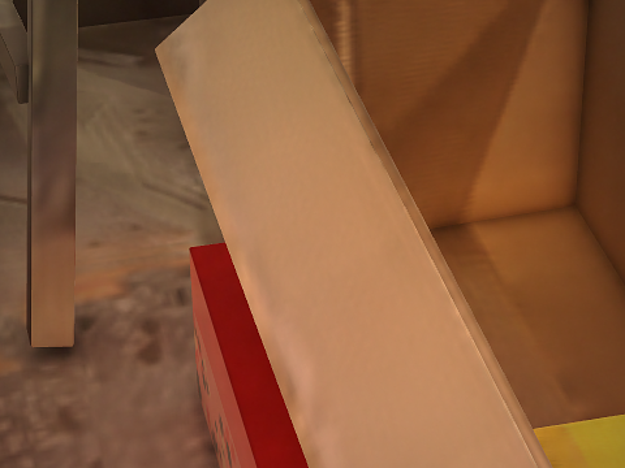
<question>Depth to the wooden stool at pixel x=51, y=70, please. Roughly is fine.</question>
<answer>134 centimeters</answer>
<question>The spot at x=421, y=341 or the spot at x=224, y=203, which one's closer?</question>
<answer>the spot at x=421, y=341</answer>
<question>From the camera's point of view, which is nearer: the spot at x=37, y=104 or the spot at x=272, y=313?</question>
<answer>the spot at x=272, y=313</answer>
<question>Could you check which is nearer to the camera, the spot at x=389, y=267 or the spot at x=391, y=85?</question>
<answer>the spot at x=389, y=267</answer>
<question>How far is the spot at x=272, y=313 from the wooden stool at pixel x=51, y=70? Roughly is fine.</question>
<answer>42 centimeters</answer>
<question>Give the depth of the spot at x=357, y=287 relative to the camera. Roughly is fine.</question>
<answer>94 centimeters</answer>
